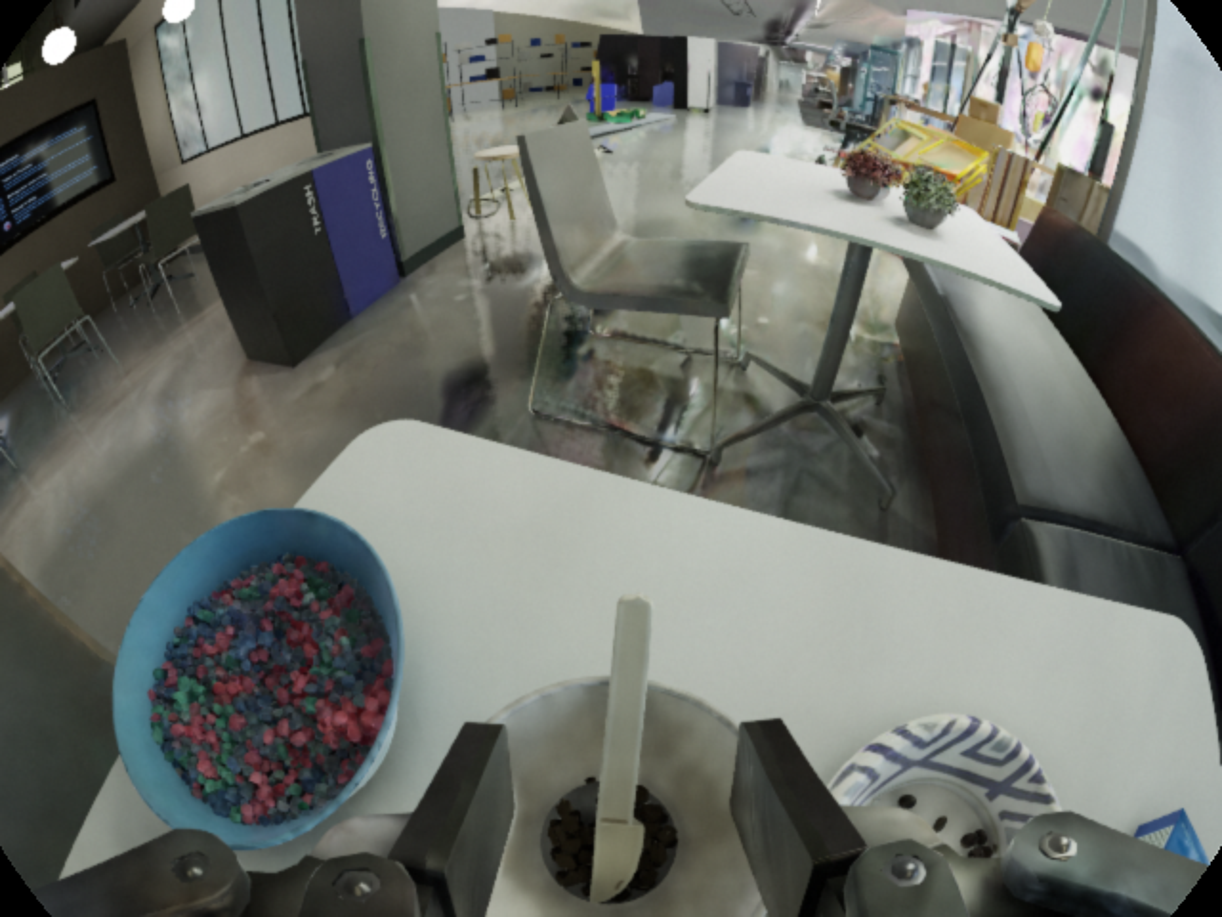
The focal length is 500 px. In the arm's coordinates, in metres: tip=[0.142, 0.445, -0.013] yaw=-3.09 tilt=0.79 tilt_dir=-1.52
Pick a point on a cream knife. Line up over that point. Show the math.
Cream knife: pixel (619, 868)
Spot straight below the gripper: (619, 801)
Gap right in the picture ≈ 0.000 m
Gap up in the picture ≈ -0.024 m
Picture right, in the arm's axes = (cos(yaw), sin(yaw)) = (cos(-3.09), sin(-3.09)) = (-0.999, -0.052)
Picture up, in the arm's axes = (-sin(yaw), cos(yaw)) = (0.052, -0.999)
Move = gap right · picture right + gap up · picture up = 0.000 · (-0.999, -0.052) + (-0.024) · (0.052, -0.999) = (-0.001, 0.024) m
Target = tip + move = (0.142, 0.445) + (-0.001, 0.024) = (0.141, 0.469) m
Distance to move = √((-0.001)² + 0.024²) = 0.024 m
Lined up to begin with (within 0.02 m)? 0.024 ≥ 0.02, so no
